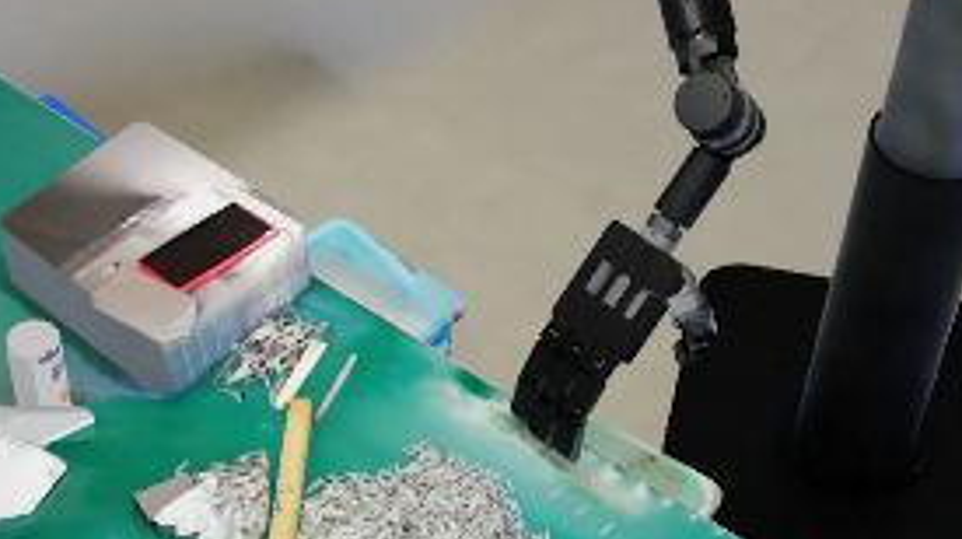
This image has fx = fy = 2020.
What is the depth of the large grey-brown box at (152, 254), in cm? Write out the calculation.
Real size ≈ 29.7 cm
Edges: (87, 339), (220, 168)
Apparent size = √((220 - 87)² + (339 - 168)²) = 217 px
Depth = focal length × real size / apparent size = 2020 × 29.7 / 217 = 276.5 cm
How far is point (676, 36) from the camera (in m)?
2.243
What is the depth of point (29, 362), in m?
2.425
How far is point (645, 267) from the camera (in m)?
2.316
